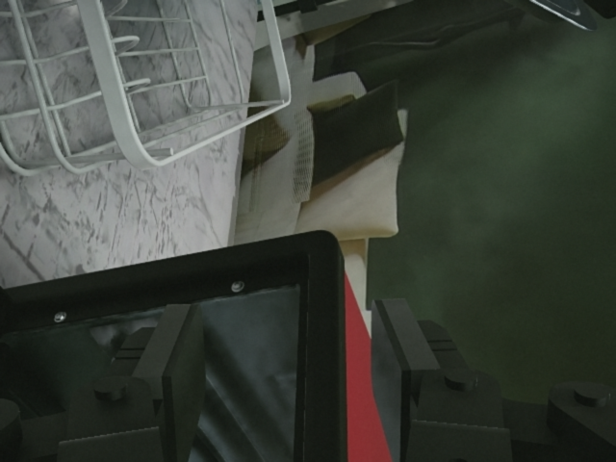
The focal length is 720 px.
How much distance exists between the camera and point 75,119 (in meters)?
0.499

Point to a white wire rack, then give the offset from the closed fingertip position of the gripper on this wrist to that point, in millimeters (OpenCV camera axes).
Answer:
(122, 101), offset (-86, -89, 200)

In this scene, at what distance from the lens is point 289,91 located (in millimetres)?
722

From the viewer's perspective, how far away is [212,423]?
14.67 inches

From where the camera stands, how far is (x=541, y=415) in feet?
0.367

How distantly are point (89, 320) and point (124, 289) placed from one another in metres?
0.021

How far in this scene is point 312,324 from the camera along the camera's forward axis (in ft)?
0.901

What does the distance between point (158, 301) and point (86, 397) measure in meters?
0.210

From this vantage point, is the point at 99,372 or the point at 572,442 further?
the point at 99,372

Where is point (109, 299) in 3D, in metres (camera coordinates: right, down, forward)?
(-0.090, 0.031, 0.327)

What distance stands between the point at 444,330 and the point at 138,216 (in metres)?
0.450

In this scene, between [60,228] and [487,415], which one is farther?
[60,228]

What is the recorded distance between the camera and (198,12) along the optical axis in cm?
81.1

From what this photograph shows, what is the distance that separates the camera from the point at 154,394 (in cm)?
11.9

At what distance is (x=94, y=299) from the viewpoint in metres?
0.330

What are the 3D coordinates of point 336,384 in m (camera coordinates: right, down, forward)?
(0.010, 0.054, 0.253)

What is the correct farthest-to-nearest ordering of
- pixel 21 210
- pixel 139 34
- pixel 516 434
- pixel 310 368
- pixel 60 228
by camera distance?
pixel 139 34
pixel 60 228
pixel 21 210
pixel 310 368
pixel 516 434

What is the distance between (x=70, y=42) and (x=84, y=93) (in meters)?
0.037
